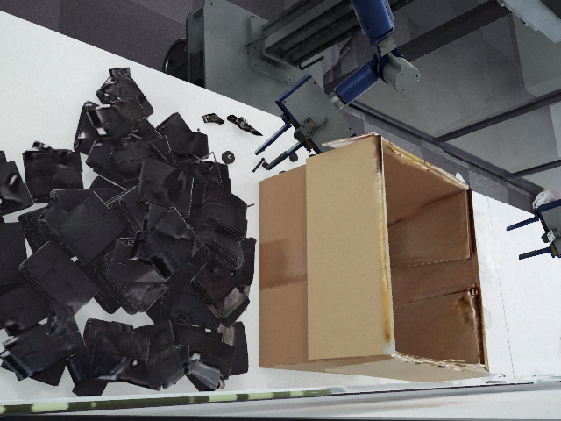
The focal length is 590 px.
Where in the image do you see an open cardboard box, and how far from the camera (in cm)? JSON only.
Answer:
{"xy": [382, 257], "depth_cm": 94.1}

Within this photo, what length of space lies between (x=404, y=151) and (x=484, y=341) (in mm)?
392

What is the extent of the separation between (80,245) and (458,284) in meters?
0.743

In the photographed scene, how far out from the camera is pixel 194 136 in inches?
39.79

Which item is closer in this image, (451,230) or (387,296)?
(387,296)

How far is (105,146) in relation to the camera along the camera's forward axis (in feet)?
3.016

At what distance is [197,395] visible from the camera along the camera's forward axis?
0.625 m

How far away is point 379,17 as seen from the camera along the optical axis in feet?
3.363

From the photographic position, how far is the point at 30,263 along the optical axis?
2.519 ft

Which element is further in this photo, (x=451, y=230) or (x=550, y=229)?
(x=550, y=229)

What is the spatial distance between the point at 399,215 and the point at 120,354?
28.15 inches

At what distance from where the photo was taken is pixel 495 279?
1.816 m

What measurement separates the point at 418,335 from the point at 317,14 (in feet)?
3.069

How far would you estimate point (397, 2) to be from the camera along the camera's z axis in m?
1.601

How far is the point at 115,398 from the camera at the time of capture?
1.840 feet

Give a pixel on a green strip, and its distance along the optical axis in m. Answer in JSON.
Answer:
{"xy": [53, 406], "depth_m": 0.514}

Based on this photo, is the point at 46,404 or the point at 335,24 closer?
the point at 46,404

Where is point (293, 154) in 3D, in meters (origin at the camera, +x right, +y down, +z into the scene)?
(0.028, -0.124, 1.302)

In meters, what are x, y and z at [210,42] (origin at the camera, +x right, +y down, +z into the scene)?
(-0.204, -0.491, 1.717)
